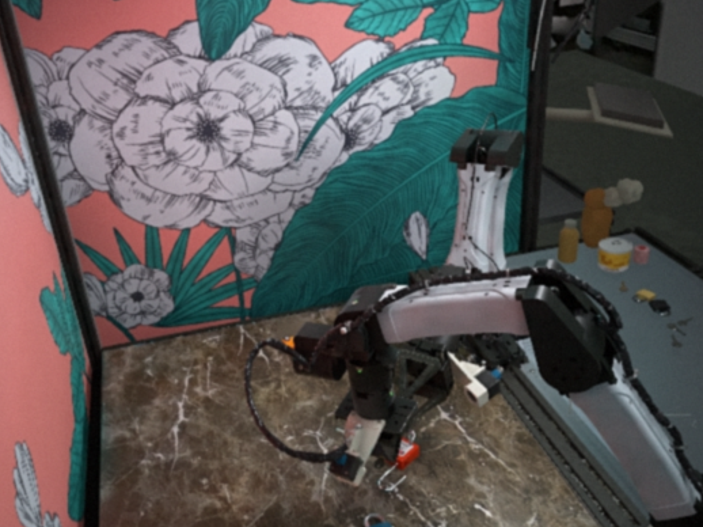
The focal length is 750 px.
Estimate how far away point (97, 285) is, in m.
1.610
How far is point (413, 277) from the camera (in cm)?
171.1
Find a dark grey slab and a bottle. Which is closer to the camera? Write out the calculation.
Dark grey slab: at (622, 110), depth ≈ 140.6 cm
Bottle: at (569, 238), depth ≈ 164.7 cm
Compare the depths: 140.6 < 164.7
Closer to the camera: dark grey slab
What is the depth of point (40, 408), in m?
1.126
